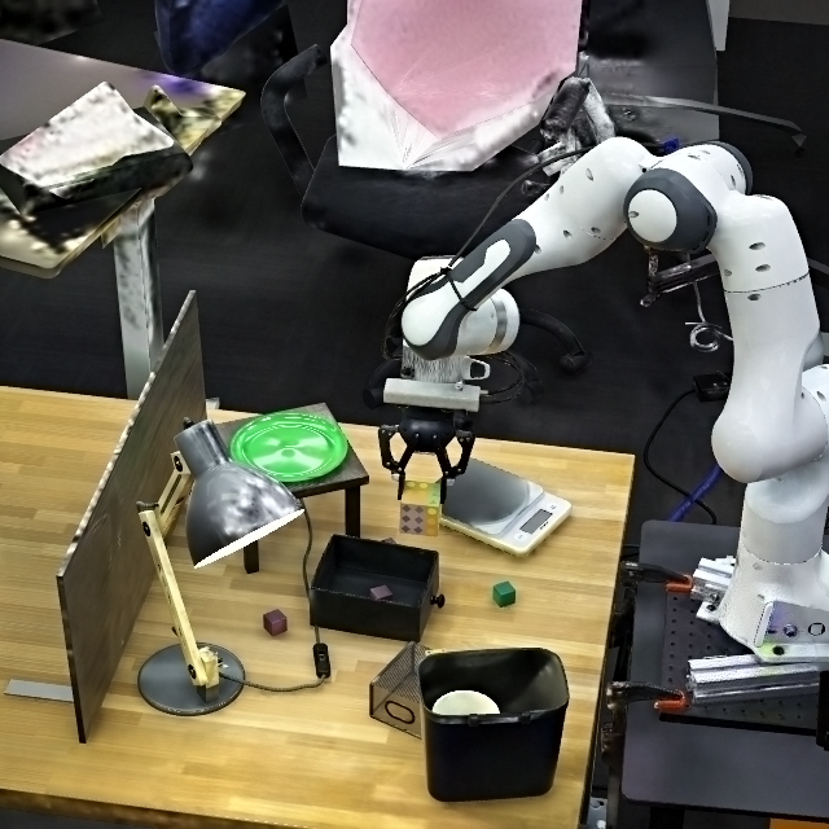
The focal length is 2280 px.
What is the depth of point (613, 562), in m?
3.416
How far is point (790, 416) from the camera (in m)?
2.878
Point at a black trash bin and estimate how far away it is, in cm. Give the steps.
Location: (504, 764)
Opposite edges: (490, 649), (501, 799)
Size in the image = sqrt((501 - 490)**2 + (799 - 649)**2) = 150 px
True size ~ 19.7 cm
Distance = focal length * true size / size in the image = 2280 * 19.7 / 150 = 299.4 cm
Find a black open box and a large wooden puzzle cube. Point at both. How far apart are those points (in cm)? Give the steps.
Black open box: pixel (415, 575), depth ~ 335.8 cm
Large wooden puzzle cube: pixel (419, 498), depth ~ 327.9 cm
Gap in the image plane ~ 11.8 cm
Depth gap = 335.8 - 327.9 = 7.9 cm
Total distance = sqrt(gap in the image plane**2 + depth gap**2) = sqrt(11.8**2 + 7.9**2) = 14.2 cm
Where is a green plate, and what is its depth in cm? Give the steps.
Location: (293, 454)
Opposite edges: (230, 446), (348, 446)
Size in the image = 348 - 230 = 118 px
True size ~ 17.5 cm
Distance = focal length * true size / size in the image = 2280 * 17.5 / 118 = 338.1 cm
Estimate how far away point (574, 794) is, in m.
3.010
